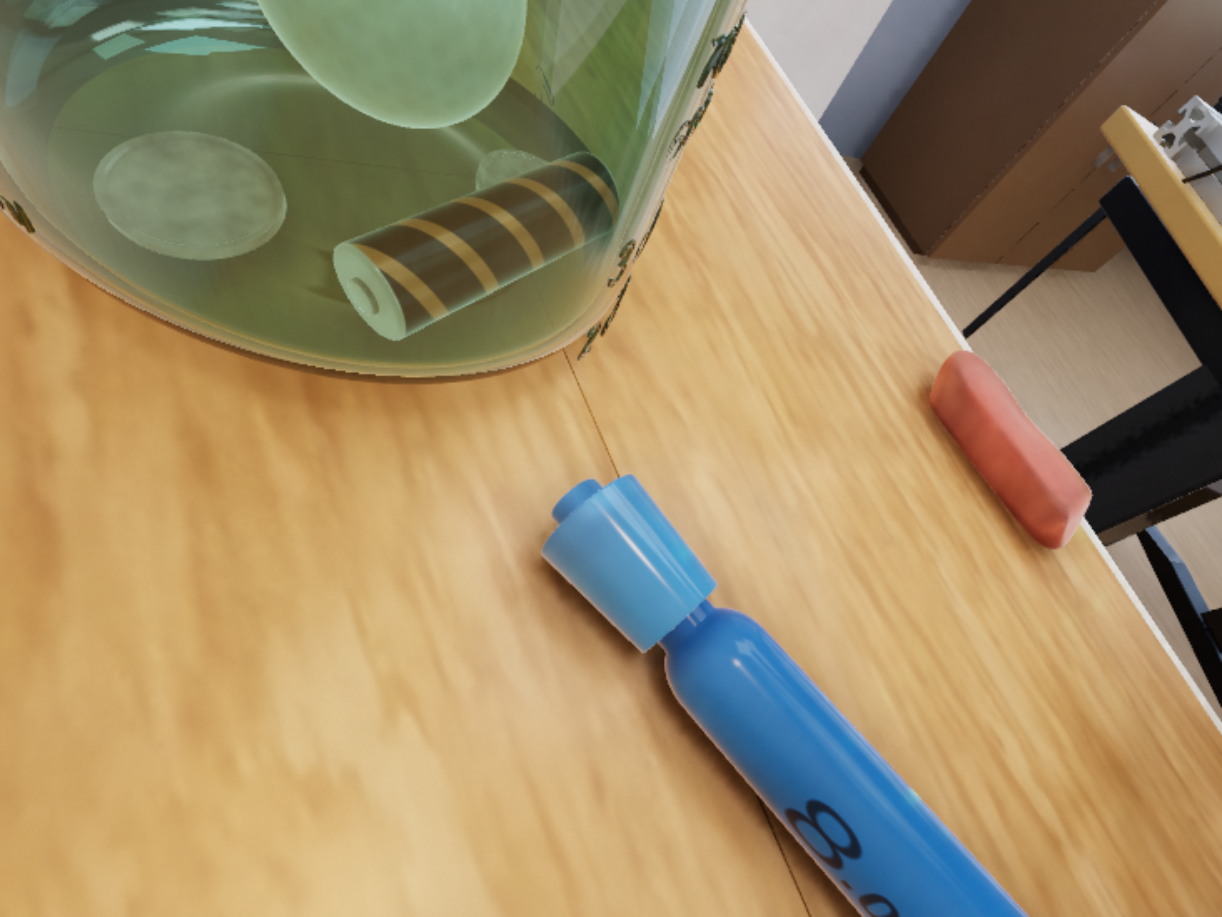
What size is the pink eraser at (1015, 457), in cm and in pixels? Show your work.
Real size: about 5.4 cm
Edge pixels: (941, 367), (1075, 530)
Size in pixels = sqrt((1075 - 941)^2 + (530 - 367)^2) = 211 px
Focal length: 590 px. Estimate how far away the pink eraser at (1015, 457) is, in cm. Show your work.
Depth = focal length * real size / size in pixels = 590 * 5.4 / 211 = 15.1 cm
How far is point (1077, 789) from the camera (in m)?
0.12
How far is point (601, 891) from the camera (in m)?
0.08
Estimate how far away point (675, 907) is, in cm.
8.0
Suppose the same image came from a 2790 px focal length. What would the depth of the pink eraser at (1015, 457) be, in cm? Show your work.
Depth = focal length * real size / size in pixels = 2790 * 5.4 / 211 = 71.4 cm
